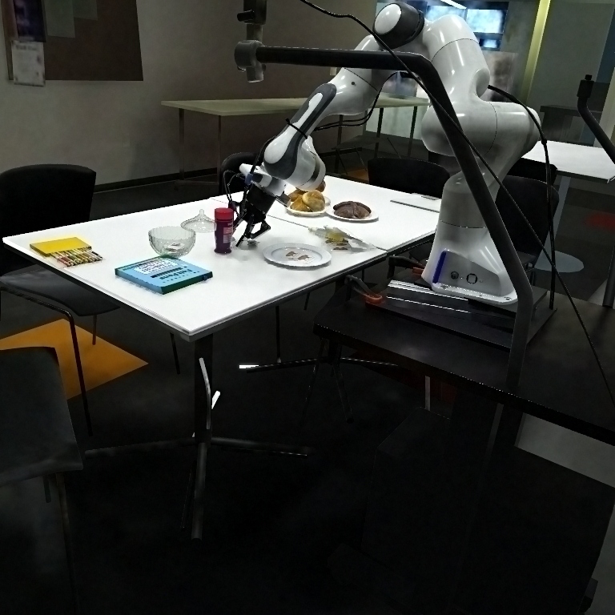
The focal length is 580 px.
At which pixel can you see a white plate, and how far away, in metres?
(274, 254), 1.601 metres

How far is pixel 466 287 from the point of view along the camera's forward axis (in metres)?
1.246

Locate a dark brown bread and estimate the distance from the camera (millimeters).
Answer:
[354, 208], 1996 millimeters

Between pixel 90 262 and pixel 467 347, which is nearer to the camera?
pixel 467 347

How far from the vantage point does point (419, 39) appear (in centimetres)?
128.4

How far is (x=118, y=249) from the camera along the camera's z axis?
60.83 inches

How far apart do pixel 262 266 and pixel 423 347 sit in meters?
0.545

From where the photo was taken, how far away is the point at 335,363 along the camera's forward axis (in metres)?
2.429

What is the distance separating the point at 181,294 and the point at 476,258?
652mm

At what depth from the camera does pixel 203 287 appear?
135.6 centimetres

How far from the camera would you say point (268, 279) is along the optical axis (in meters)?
1.434

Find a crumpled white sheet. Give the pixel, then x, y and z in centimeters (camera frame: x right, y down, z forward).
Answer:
(353, 241), at (13.5, -19.4, 170.1)

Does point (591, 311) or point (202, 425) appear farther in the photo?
point (202, 425)

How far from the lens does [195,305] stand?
1259 millimetres

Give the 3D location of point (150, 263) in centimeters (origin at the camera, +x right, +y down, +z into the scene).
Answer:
(-38.4, -10.9, 142.0)

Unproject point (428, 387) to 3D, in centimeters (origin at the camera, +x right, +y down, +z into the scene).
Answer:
(37.7, 25.2, 181.3)

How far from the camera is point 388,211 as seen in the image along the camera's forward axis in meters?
2.138

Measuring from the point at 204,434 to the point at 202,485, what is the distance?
0.181 m

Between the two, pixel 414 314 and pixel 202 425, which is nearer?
pixel 414 314

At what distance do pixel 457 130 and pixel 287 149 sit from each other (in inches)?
27.45

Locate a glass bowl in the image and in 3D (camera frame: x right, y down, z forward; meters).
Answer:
(171, 246), at (-0.348, -0.157, 1.484)

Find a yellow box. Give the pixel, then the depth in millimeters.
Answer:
(44,251), 1460 millimeters
